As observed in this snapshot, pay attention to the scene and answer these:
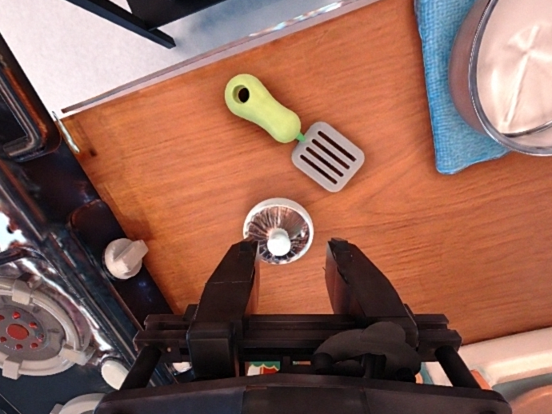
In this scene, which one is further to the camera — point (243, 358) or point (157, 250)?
point (157, 250)

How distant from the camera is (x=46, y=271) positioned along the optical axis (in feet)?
0.518

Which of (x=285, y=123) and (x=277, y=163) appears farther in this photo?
(x=277, y=163)

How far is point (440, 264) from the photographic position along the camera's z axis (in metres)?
0.197

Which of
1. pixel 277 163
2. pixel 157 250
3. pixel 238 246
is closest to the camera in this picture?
pixel 238 246

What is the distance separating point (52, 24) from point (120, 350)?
1016mm

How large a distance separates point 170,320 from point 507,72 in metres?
0.203

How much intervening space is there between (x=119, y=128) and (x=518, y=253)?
0.976 ft

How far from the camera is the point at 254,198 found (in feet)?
0.593

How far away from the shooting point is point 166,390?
0.206 feet

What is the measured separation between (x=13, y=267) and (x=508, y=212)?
32.3 centimetres

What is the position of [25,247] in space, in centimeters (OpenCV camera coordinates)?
(-13.9, 2.2, 14.7)

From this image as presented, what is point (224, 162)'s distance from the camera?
0.172 meters

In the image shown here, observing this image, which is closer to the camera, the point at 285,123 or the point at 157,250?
the point at 285,123

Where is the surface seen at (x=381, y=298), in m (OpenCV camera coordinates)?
(0.033, 0.029, 0.081)

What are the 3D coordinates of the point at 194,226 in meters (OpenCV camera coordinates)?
(-0.059, 0.014, 0.190)

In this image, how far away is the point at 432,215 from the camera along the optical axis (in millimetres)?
182

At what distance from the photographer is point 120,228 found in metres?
0.186

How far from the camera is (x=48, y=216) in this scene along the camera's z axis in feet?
0.474

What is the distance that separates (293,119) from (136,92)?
0.097m

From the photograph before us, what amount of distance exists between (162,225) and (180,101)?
0.288ft

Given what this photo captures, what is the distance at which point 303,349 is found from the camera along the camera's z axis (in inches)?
3.26

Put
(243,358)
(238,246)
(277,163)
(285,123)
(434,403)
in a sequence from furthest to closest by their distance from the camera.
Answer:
1. (277,163)
2. (285,123)
3. (238,246)
4. (243,358)
5. (434,403)
